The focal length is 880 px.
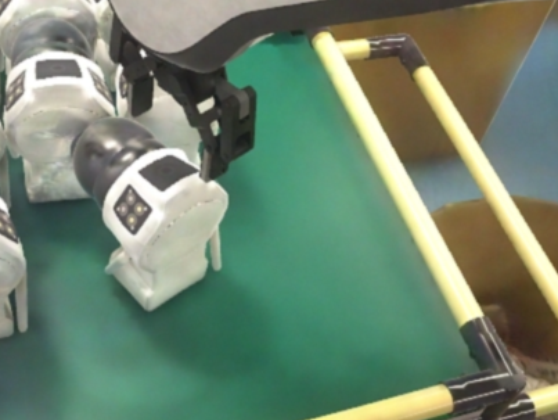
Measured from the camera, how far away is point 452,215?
1332 millimetres

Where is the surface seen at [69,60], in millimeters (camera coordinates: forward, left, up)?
(841, 201, 143)

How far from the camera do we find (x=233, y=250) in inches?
36.25

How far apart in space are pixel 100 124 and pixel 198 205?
128 mm

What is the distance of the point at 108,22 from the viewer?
0.950 m

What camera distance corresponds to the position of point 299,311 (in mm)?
886

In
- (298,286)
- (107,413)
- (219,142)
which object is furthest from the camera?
(298,286)

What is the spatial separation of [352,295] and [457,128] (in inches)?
14.06

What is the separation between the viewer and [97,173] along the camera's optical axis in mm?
795

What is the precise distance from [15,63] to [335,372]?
435 millimetres

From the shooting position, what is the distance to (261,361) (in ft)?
2.767

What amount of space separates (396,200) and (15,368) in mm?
430

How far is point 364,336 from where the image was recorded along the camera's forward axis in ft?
2.891

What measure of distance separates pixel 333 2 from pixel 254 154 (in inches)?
25.06

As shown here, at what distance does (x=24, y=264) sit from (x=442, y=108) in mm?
645

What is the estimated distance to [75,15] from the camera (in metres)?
0.920

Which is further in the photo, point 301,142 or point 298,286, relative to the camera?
point 301,142

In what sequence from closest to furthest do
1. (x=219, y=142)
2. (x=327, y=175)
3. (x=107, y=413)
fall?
1. (x=219, y=142)
2. (x=107, y=413)
3. (x=327, y=175)

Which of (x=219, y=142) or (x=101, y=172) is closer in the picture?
(x=219, y=142)

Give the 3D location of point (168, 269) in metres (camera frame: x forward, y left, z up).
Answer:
(0.824, 0.104, -0.056)

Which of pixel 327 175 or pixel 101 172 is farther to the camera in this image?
pixel 327 175

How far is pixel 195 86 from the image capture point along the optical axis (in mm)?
648

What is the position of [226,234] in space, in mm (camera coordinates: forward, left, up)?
(932, 56, -26)
